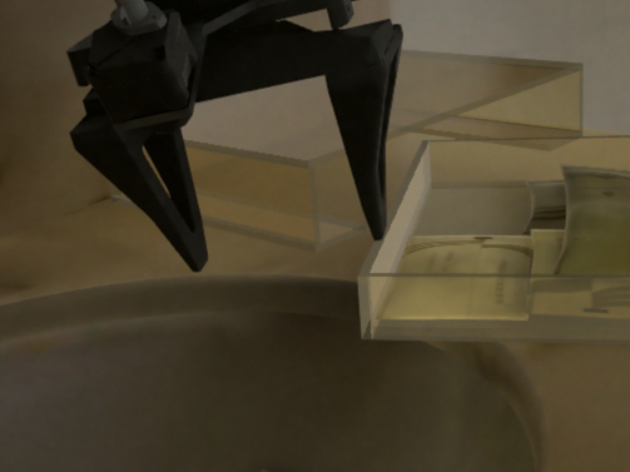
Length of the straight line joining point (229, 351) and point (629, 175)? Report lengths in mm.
240
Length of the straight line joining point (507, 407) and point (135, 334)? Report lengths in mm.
212
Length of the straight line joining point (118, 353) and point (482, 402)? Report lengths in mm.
203
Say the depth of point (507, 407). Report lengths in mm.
500
